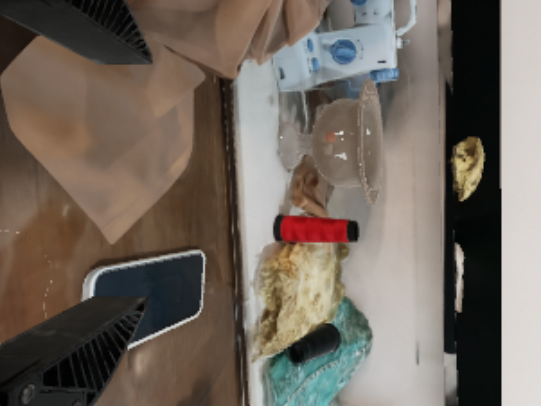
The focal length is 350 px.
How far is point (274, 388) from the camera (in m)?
0.484
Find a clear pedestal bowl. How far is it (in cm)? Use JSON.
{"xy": [335, 148], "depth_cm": 49.9}
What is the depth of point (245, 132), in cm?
48.0
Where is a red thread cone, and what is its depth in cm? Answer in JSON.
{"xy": [283, 227], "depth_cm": 54.2}
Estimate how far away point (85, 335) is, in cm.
11.9
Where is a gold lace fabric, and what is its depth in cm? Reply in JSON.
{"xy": [302, 290], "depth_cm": 56.0}
